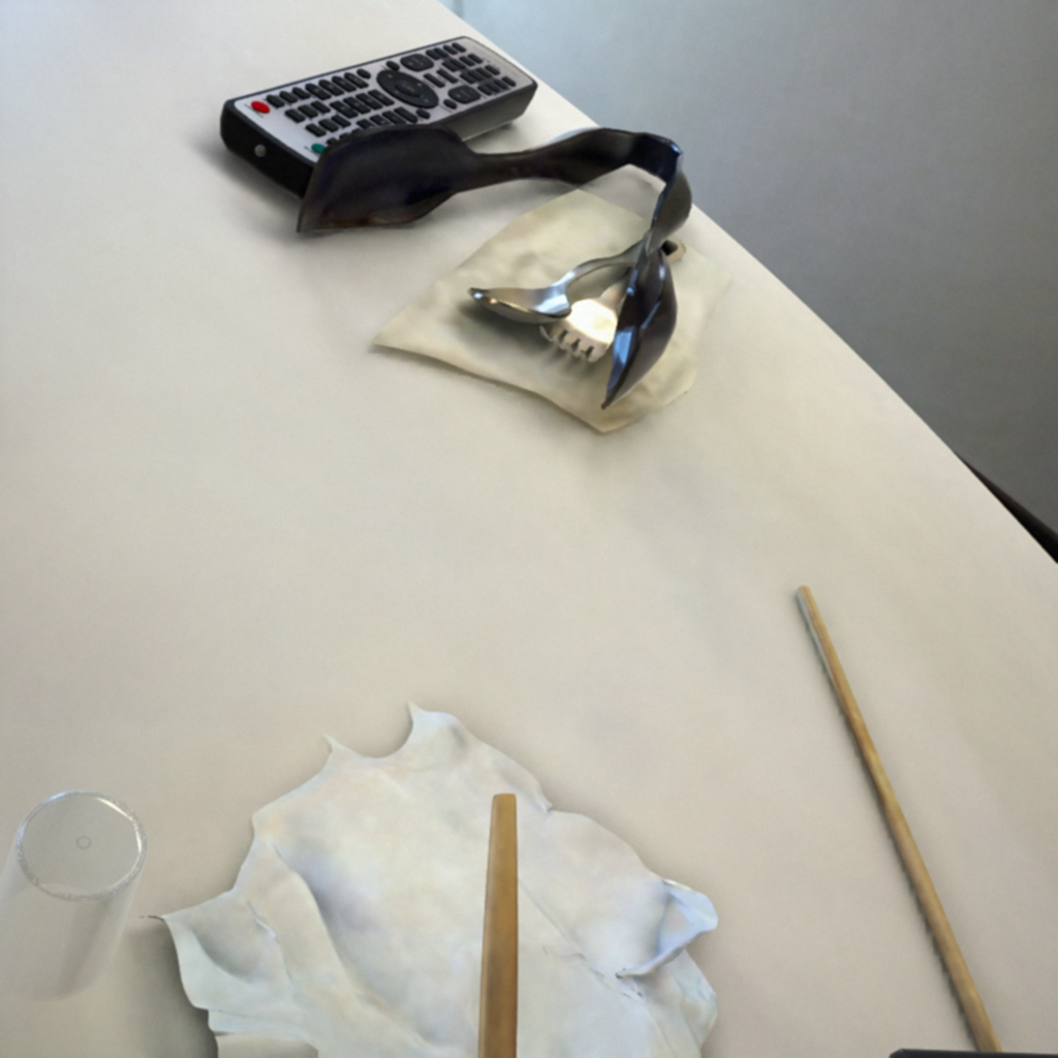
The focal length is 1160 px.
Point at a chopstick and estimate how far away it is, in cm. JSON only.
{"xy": [492, 1015], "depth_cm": 14.8}
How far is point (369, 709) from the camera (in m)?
0.296
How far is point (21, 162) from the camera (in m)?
0.400
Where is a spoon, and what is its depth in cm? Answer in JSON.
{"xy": [541, 309], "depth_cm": 46.7}
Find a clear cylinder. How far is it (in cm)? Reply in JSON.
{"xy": [62, 876], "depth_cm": 19.5}
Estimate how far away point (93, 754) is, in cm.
25.4
